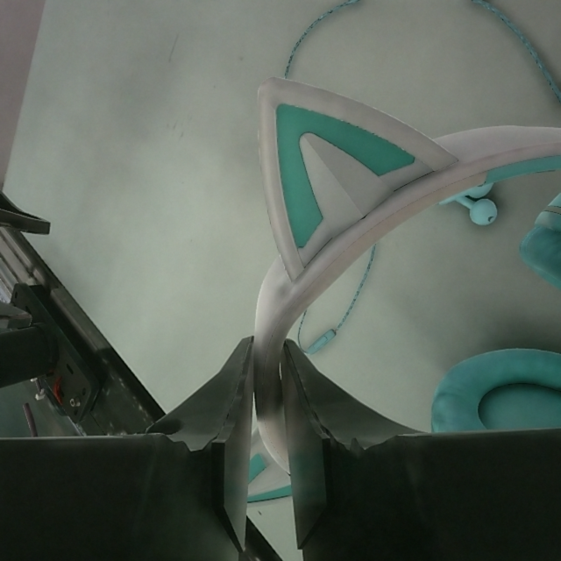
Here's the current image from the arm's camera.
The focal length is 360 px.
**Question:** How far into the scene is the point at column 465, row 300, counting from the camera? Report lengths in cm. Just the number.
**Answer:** 22.9

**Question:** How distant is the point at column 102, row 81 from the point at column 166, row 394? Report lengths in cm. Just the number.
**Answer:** 34.9

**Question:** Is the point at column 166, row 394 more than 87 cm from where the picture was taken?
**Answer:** no

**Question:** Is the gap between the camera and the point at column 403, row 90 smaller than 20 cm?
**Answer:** no

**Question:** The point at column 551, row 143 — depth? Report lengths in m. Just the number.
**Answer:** 0.090

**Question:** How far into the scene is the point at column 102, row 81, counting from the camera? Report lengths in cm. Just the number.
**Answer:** 39.8

